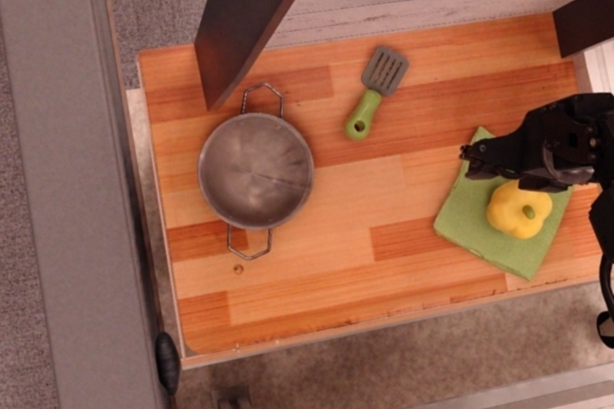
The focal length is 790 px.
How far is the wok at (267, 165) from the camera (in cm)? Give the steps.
Real size ≈ 9.9 cm
Opposite edges: (203, 196), (308, 146)
Apparent size = √((308 - 203)² + (196 - 146)²) = 116 px
Distance from the camera = focal length · real size / apparent size = 790 · 9.9 / 116 = 67.4 cm
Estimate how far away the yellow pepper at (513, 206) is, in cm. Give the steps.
Real size ≈ 4.7 cm
Opposite edges: (491, 197), (543, 220)
Apparent size = √((543 - 491)² + (220 - 197)²) = 57 px
Distance from the camera = focal length · real size / apparent size = 790 · 4.7 / 57 = 65.1 cm
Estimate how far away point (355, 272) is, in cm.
70.4
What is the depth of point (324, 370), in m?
1.22
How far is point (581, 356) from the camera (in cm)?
128.1
